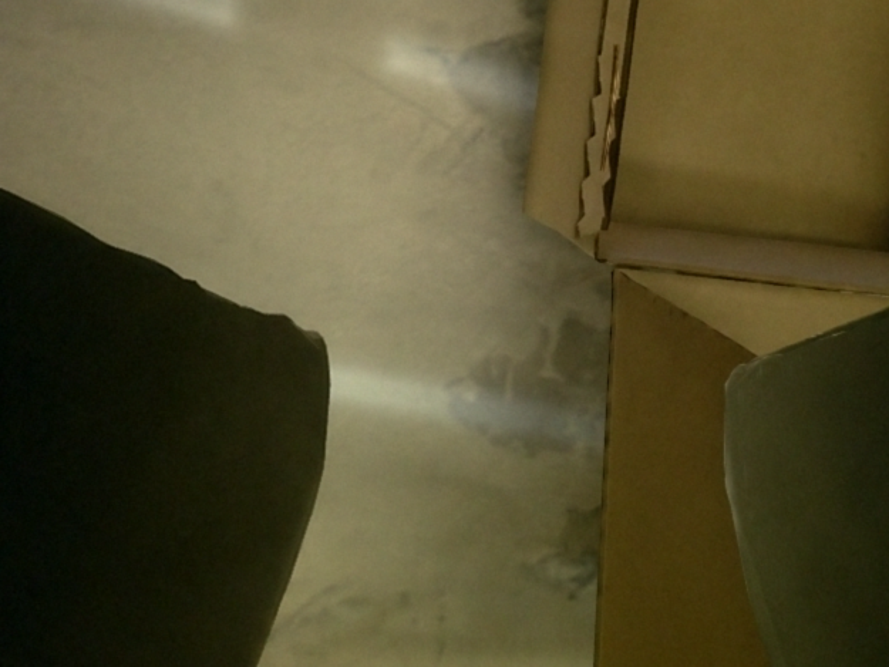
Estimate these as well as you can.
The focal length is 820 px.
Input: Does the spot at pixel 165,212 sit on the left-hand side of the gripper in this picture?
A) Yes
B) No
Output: A
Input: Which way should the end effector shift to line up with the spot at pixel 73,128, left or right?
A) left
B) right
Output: A
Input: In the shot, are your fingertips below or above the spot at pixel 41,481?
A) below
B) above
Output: B
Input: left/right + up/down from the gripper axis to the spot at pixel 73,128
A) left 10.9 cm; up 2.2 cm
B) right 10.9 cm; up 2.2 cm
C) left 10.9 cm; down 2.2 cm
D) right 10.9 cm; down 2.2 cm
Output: C
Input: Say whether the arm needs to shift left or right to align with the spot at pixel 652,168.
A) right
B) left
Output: A
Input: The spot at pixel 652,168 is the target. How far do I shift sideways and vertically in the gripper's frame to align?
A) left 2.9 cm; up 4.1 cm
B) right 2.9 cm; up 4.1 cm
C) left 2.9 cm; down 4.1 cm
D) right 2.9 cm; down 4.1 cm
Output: D
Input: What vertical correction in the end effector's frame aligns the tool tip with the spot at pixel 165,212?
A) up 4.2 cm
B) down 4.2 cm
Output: B
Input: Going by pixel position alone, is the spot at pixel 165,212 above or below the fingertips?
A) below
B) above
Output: B
